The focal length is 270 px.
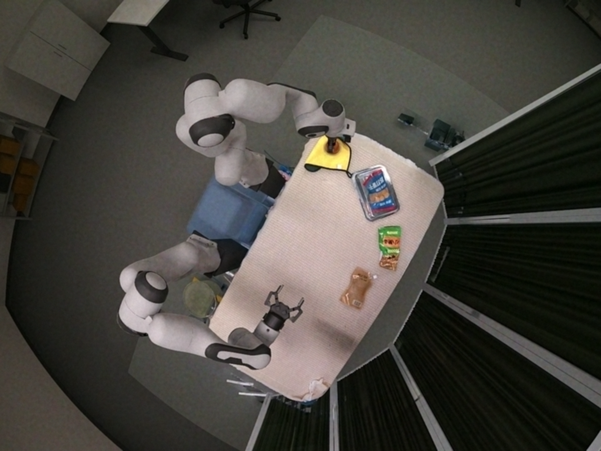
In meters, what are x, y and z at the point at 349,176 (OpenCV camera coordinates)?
(0.234, -0.234, 1.246)

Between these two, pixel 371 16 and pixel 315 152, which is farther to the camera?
pixel 371 16

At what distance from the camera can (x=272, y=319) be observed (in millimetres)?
947

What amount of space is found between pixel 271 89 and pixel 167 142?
76.07 inches

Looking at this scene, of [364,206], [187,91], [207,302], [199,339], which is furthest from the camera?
[207,302]

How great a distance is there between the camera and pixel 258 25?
2.119 m

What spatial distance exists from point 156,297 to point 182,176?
1.752 metres

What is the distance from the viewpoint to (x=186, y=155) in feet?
7.021

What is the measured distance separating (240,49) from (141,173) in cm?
150.9

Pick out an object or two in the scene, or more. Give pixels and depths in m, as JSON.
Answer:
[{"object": "silver metal tray", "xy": [361, 174], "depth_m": 1.245}, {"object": "green snack bag", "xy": [387, 258], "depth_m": 1.202}, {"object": "pale green cylinder", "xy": [206, 292], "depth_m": 1.877}, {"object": "brown drink pouch", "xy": [355, 296], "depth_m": 1.210}]

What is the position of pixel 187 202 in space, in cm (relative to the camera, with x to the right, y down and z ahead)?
(-95.5, -19.7, 212.3)

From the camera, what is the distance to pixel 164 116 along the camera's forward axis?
7.175 ft

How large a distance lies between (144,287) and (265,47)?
2.351 meters

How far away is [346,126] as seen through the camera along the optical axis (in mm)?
952

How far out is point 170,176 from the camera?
2.152 metres

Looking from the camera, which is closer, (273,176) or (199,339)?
(199,339)

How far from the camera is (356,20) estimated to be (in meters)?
2.013

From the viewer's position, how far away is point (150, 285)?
24.35 inches
